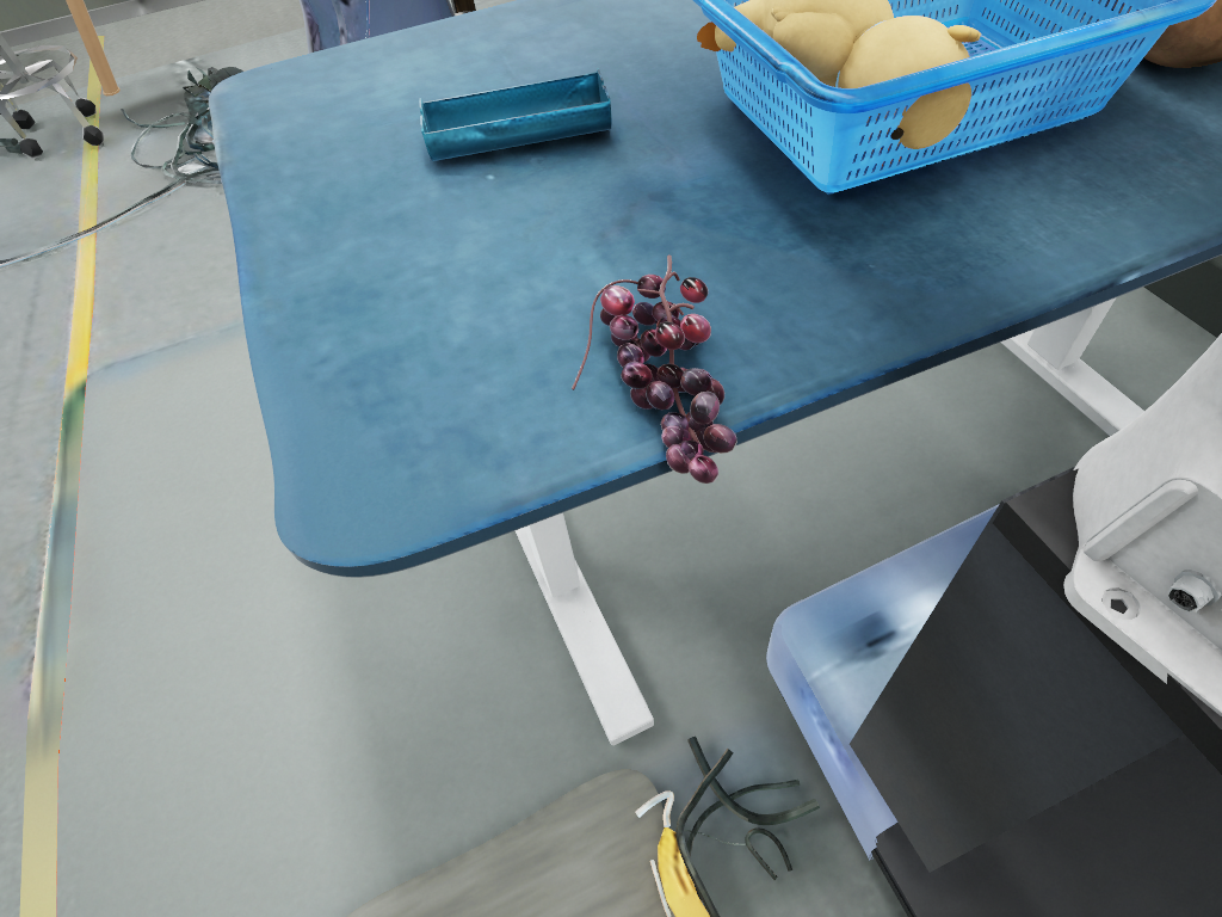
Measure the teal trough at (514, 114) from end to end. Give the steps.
Real size ≈ 17.6 cm
Edges: (421, 131), (609, 98)
Size in the image = √((609 − 421)² + (131 − 98)²) = 191 px
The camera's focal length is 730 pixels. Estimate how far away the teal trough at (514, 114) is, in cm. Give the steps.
Distance = focal length × real size / size in the image = 730 × 17.6 / 191 = 67.3 cm
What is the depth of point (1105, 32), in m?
0.530
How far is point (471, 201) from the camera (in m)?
0.650
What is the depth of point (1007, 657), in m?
0.483
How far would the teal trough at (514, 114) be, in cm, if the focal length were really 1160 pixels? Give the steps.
Distance = focal length × real size / size in the image = 1160 × 17.6 / 191 = 106.9 cm
